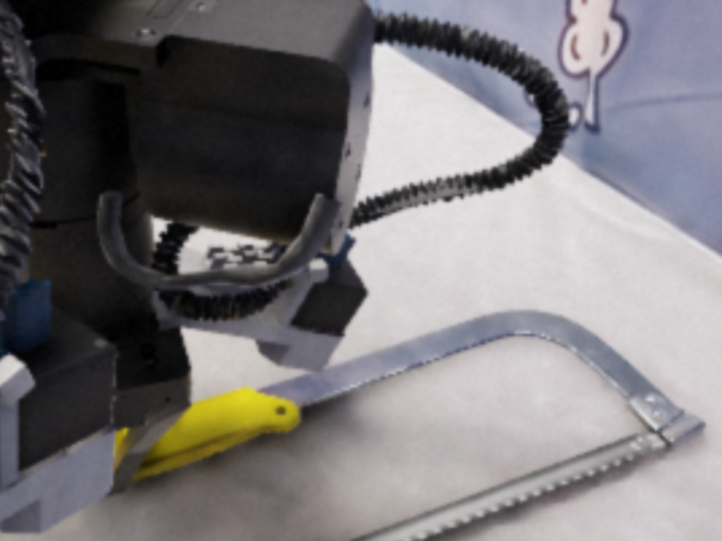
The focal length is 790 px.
- From the camera's point of view, is the surface at (297, 281) or the surface at (602, 33) farther away?
- the surface at (602, 33)
- Between the surface at (596, 469) and the surface at (251, 111), which is at greater depth?
- the surface at (596, 469)
- Work out which of the surface at (564, 219) and the surface at (4, 240) is closer to the camera.
- the surface at (4, 240)
- Give me the depth of the surface at (443, 510).
- 329 millimeters
- Using depth, how far is the surface at (297, 281) from the surface at (443, 510)?
- 111 millimeters
